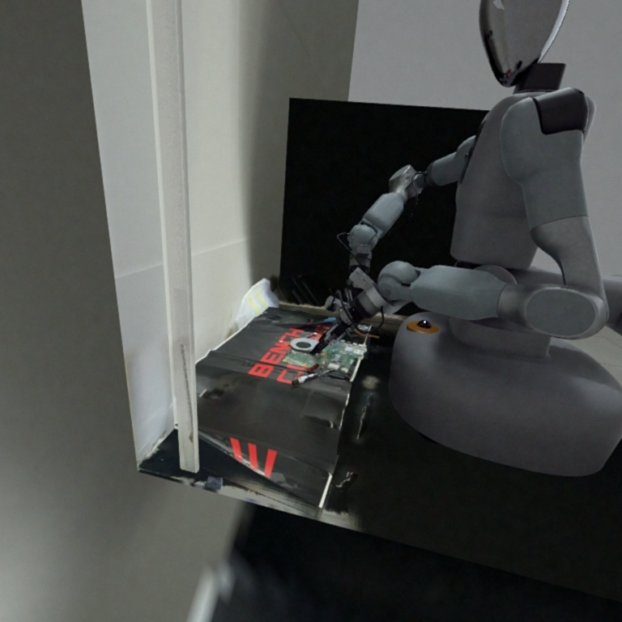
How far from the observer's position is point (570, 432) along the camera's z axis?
2.306 ft

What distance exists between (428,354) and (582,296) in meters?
0.368

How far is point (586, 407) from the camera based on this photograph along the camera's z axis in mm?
703

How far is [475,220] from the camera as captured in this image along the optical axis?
2.620ft

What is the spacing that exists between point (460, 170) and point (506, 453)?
82.4 centimetres

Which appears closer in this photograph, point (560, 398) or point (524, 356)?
point (560, 398)

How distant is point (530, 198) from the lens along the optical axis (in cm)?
60.0

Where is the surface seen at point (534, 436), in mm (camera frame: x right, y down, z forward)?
(487, 275, 722)

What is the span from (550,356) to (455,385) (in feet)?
1.029

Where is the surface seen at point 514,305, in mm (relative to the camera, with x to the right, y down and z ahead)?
(376, -10, 611)

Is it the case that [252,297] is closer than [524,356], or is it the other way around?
[524,356]

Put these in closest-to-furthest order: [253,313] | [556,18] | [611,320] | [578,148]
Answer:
[578,148]
[556,18]
[611,320]
[253,313]

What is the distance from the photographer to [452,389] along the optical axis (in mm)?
765

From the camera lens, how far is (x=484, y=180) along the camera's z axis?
2.465 ft

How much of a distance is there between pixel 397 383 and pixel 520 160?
58.4cm

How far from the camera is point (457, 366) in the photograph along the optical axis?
0.791 meters

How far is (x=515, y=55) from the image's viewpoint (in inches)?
28.21

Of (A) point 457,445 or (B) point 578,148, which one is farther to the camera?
(A) point 457,445

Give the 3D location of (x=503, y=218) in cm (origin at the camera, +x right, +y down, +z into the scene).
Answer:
(45.0, -21.7, 77.4)

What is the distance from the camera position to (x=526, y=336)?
0.818m

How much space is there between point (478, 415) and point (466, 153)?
2.511ft

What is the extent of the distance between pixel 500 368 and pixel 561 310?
28.1cm

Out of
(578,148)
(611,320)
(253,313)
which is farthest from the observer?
(253,313)
